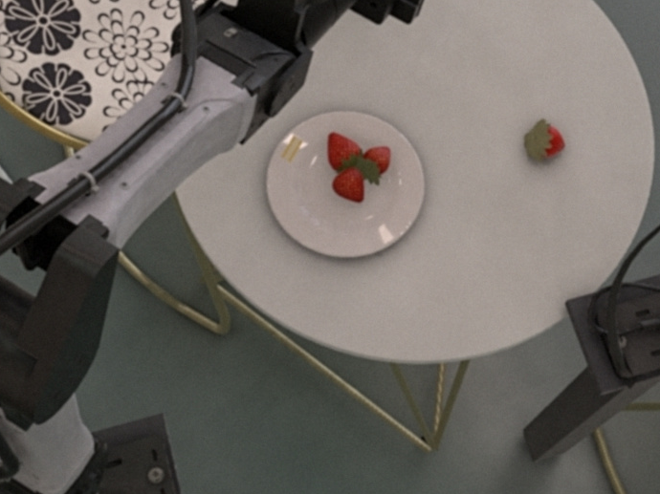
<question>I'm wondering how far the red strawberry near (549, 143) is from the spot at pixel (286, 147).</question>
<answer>About 27 cm.</answer>
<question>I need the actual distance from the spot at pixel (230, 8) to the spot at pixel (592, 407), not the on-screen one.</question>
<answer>About 78 cm.</answer>
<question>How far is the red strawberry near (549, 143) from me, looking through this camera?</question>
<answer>About 115 cm.</answer>
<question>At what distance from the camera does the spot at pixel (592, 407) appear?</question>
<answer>About 140 cm.</answer>
